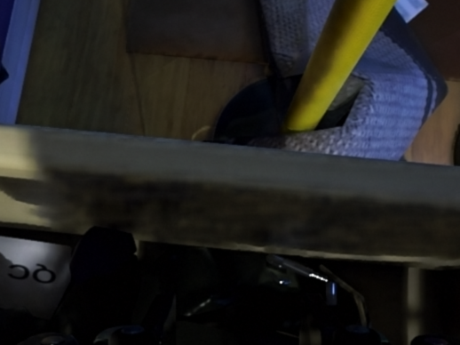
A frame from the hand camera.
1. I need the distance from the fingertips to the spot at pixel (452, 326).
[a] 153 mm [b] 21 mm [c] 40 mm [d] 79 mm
a
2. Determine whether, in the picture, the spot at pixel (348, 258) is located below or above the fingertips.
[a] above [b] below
a
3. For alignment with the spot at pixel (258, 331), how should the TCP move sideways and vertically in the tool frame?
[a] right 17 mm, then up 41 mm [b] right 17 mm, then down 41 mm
b
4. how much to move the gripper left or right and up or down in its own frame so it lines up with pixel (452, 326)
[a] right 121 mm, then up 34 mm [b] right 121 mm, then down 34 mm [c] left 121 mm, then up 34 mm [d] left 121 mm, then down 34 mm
b
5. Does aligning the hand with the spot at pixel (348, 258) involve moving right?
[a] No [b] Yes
b
